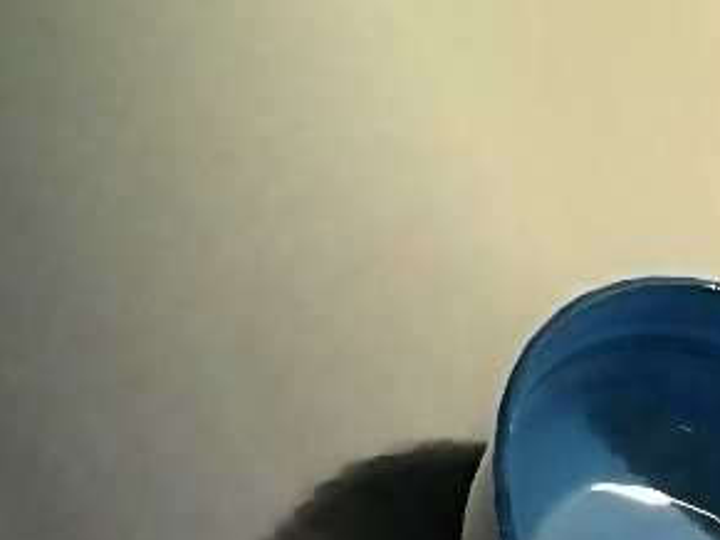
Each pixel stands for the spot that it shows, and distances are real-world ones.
Query: How far is the spot at (196, 234) away from the spot at (471, 219)? A rough figure will do. Spell it out.
Result: Seven centimetres
Query: Could you check if the spot at (196, 234) is closer to the camera than 16 centimetres? (yes/no)
Result: No
Query: Determine the distance from the spot at (441, 491) to the spot at (152, 80). A rough figure will do. Spell it out.
Result: Ten centimetres
Query: Is the spot at (681, 63) less than 30 centimetres away from where the picture was taken? (yes/no)
Result: No
Query: How far away does the spot at (471, 219) sit from the point where this was shot? A rough figure will do. Spell it out.
Result: Thirty-nine centimetres
Query: What's the depth to the spot at (60, 182)? A rough figure will do. Spell it out.
Result: Thirty-five centimetres
Query: Tell me how far into the scene the spot at (496, 40) sits, measured from the camera. A rough figure will do. Spell it out.
Result: Forty-three centimetres
Query: Is the spot at (152, 80) more distant from the camera than 60 centimetres? (yes/no)
Result: No
